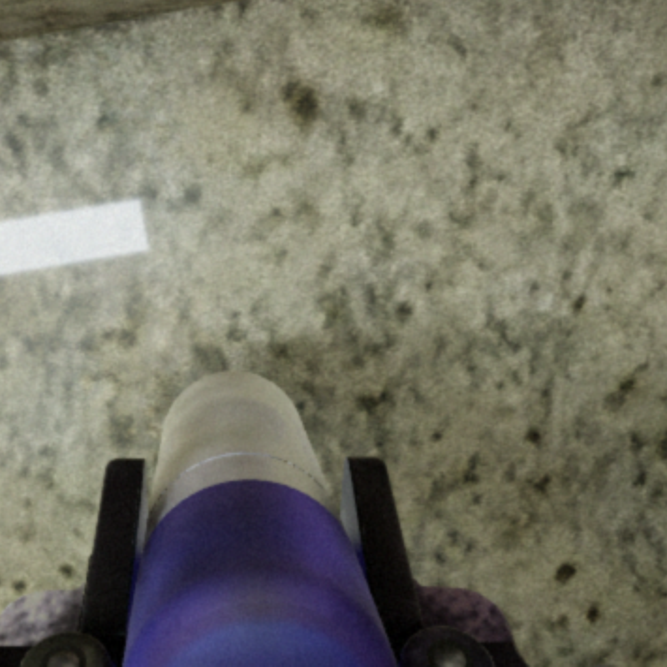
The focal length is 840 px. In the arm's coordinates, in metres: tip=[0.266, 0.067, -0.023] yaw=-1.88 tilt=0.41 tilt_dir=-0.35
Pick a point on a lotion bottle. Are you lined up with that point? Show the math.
Lotion bottle: pixel (215, 429)
Spot straight below the gripper: (230, 409)
Gap right in the image ≈ -0.005 m
Gap up in the image ≈ 0.010 m, after correcting for the viewing angle (in raw pixels, the point is below the landing spot)
Image right, in the arm's axes = (cos(yaw), sin(yaw)) = (cos(-1.88), sin(-1.88)) = (-0.304, -0.953)
Image up, in the arm's axes = (-sin(yaw), cos(yaw)) = (0.953, -0.304)
Move = gap right × image right + gap up × image up = -0.005 × (-0.304, -0.953) + 0.010 × (0.953, -0.304) = (0.011, 0.002) m
Goal = tip + move = (0.266, 0.067) + (0.011, 0.002) = (0.277, 0.069) m
Distance to move = √(0.011² + 0.002²) = 0.011 m
Lined up (within 0.02 m)? 0.011 < 0.02, so yes
